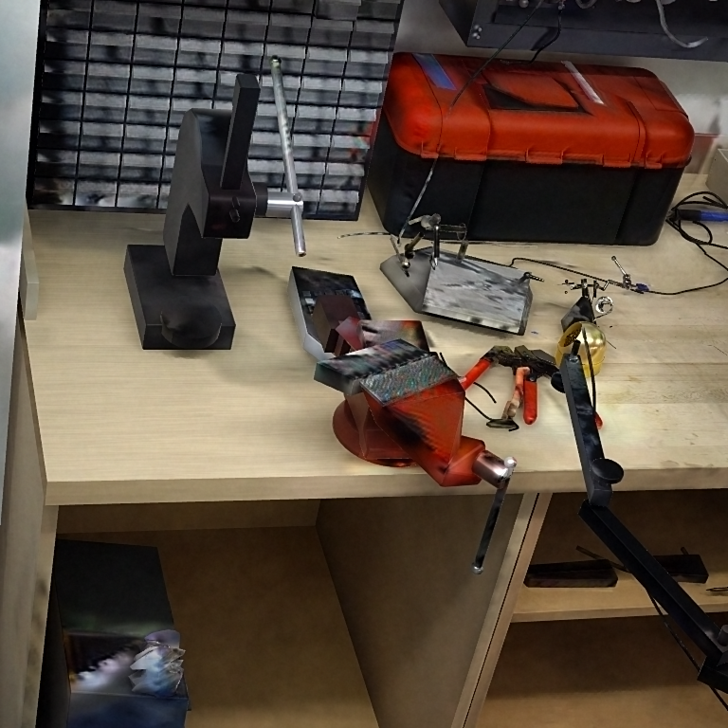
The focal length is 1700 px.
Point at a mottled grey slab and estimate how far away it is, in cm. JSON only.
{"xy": [476, 301], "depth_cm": 240.8}
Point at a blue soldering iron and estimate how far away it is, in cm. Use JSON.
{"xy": [684, 216], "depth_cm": 277.1}
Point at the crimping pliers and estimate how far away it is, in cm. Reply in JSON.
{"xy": [498, 354], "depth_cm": 235.6}
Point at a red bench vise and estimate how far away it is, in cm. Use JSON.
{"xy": [385, 415], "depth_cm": 200.1}
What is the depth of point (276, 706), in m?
2.841
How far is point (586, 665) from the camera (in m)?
2.790
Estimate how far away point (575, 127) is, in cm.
253.1
